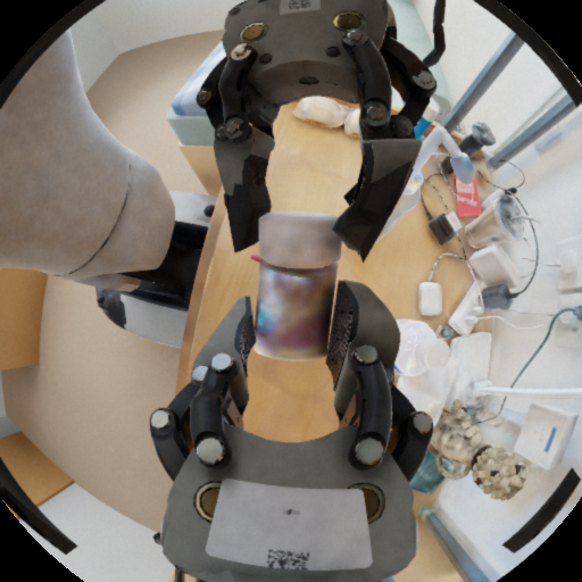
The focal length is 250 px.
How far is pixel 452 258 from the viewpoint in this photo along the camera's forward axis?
0.397 meters

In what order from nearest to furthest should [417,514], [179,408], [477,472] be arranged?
1. [179,408]
2. [477,472]
3. [417,514]

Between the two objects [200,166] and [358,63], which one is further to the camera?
[200,166]

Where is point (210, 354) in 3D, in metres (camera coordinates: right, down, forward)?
(-0.033, 0.026, 0.095)

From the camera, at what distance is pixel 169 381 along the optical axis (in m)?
1.115

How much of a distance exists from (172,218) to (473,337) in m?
0.597

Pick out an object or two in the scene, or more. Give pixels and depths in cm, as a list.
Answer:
- black power adapter [495,299]: 32.3 cm
- black electric shaver [482,133]: 26.8 cm
- white power strip [459,319]: 35.9 cm

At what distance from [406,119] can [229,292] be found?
36.7cm

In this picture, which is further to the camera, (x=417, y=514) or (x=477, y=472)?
(x=417, y=514)

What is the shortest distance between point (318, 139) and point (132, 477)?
1.993 m

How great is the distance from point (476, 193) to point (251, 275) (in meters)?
0.508

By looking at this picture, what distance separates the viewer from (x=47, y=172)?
11.8cm

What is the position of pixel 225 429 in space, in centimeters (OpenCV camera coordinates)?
(-2.0, 4.1, 6.4)

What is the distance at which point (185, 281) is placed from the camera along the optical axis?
88.3 centimetres

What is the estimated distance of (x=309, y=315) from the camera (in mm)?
112

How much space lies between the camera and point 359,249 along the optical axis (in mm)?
82

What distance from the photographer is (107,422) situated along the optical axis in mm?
1089

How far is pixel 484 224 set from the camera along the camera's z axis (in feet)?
1.071
